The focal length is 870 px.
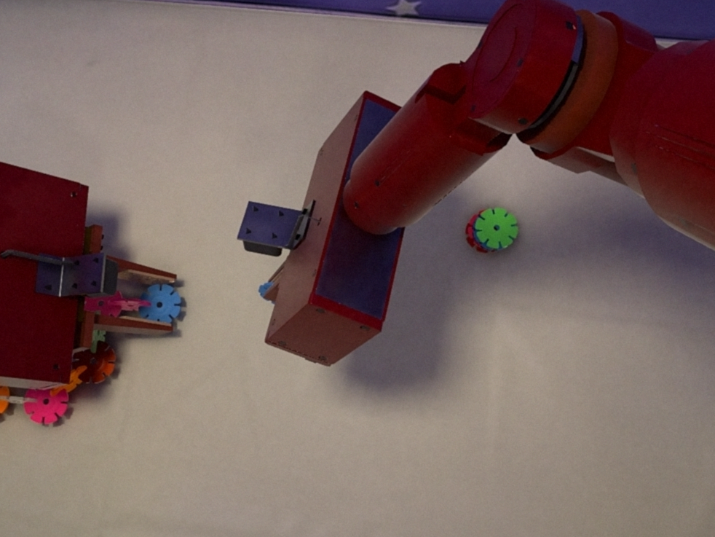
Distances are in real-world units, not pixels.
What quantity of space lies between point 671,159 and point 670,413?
1.450 feet

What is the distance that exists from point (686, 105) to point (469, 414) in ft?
1.412

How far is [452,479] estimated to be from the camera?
2.092 ft

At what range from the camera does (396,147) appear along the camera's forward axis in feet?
1.335

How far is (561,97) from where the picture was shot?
1.130 ft

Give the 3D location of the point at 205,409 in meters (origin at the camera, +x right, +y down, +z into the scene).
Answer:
(-0.115, 0.107, 0.656)

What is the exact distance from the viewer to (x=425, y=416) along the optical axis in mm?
650

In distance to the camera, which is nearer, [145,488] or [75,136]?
[145,488]

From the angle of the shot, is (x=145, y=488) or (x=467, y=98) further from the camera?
(x=145, y=488)

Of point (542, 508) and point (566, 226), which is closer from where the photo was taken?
point (542, 508)

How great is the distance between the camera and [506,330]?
2.187 ft

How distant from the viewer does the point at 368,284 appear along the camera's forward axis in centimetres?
45.8

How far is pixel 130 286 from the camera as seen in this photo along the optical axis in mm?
684

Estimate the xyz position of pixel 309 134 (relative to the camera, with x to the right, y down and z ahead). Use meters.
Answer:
(-0.039, -0.111, 0.716)

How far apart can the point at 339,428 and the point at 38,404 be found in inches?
8.83

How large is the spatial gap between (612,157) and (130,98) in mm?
504

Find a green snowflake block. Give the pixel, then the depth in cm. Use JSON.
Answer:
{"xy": [487, 215], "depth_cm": 67.8}

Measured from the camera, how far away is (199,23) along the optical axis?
74.6cm
